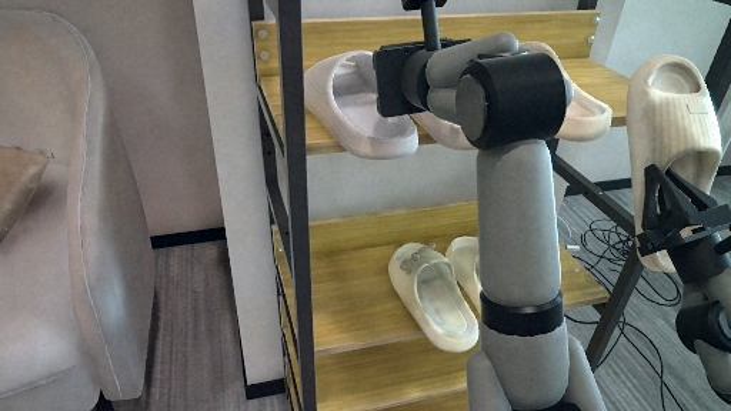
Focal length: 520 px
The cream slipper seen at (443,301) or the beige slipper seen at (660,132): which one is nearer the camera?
The beige slipper
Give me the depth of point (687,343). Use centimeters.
Approximately 58.4 cm
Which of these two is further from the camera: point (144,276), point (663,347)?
Point (663,347)
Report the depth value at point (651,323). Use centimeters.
Approximately 156.4 cm
